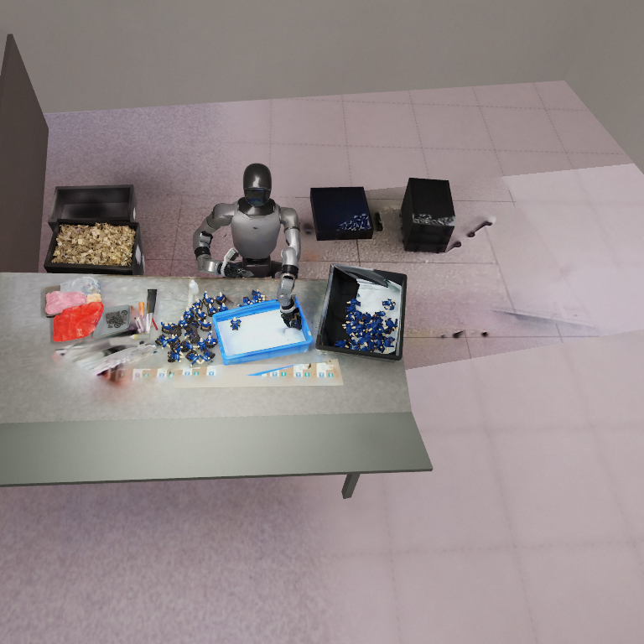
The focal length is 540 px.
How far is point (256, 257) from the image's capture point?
96.20 inches

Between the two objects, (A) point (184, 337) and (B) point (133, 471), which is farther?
(A) point (184, 337)

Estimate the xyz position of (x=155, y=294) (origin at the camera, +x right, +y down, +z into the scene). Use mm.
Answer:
(-714, -117, 2324)

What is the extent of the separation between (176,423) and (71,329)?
59.5 cm

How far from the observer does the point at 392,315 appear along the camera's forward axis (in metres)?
2.374

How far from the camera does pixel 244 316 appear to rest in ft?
7.577

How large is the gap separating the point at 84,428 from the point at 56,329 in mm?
446

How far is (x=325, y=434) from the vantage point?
6.666 ft

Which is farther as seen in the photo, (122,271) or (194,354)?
(122,271)

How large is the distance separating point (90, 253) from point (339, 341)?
1.208 meters

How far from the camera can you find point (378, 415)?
2.095 metres

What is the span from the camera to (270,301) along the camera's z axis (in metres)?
2.295

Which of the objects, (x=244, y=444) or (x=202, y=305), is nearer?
(x=244, y=444)

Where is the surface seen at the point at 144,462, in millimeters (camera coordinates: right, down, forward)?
(-627, 497, 1917)

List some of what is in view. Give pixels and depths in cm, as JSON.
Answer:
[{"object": "pink plastic bag", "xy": [63, 300], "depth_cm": 221.2}, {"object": "red plastic bag", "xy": [70, 327], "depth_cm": 216.3}, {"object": "blue tray", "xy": [220, 316], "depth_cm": 225.0}]

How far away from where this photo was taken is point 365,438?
2037 mm

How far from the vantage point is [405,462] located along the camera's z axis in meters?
1.994

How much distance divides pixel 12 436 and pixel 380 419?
1.339 m
